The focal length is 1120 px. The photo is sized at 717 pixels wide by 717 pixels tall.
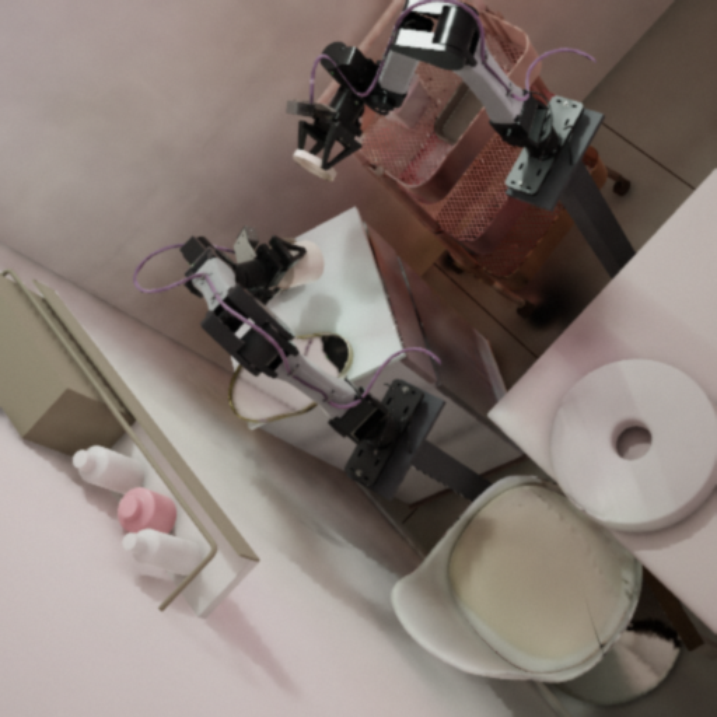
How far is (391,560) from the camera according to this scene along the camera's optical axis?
101.56 inches

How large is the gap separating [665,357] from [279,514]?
2.566ft

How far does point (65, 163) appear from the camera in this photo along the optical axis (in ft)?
7.255

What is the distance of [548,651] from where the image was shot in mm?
2114

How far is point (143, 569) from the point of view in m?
1.437

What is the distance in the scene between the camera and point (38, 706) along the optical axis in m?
1.002

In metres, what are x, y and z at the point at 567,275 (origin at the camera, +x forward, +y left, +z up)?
(3.026, -0.563, 0.224)

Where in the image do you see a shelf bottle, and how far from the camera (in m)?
[142, 551], 1.379 m

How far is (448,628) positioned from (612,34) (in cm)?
175.1

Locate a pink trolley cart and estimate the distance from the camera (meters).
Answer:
(432,179), 2.382 meters

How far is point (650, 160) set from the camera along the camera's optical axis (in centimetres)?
302.5

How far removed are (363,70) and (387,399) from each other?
0.603 metres

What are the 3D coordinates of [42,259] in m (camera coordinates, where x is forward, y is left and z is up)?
(2.329, 0.654, 0.204)

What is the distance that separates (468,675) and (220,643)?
37.78 inches

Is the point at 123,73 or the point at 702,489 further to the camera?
the point at 123,73

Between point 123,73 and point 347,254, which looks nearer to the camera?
point 123,73

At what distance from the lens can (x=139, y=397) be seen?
208.2cm

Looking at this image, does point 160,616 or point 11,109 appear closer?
point 160,616

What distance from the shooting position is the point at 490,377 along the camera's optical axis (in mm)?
2841
